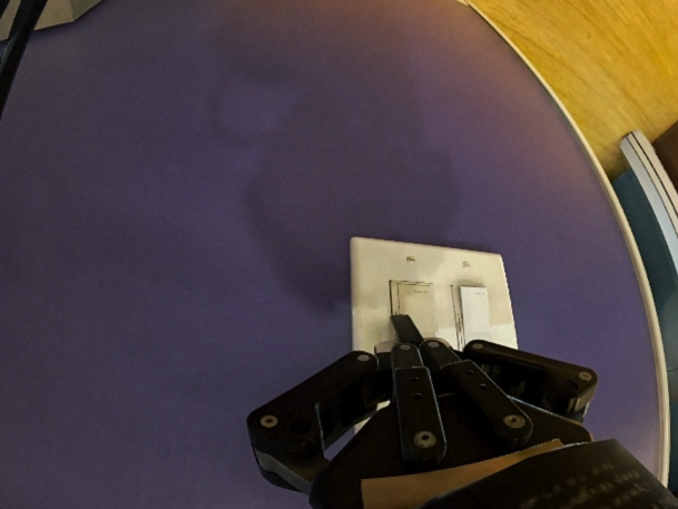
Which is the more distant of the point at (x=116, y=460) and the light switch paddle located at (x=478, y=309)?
The light switch paddle located at (x=478, y=309).
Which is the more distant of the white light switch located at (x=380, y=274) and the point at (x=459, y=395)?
The white light switch located at (x=380, y=274).
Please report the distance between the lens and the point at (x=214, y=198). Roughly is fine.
Around 18 cm.
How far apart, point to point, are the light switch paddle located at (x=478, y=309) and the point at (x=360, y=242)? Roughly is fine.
Around 9 cm.
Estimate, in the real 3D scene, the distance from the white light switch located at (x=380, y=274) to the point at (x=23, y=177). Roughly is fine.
Around 30 cm.
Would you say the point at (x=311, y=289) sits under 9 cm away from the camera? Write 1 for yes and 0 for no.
0
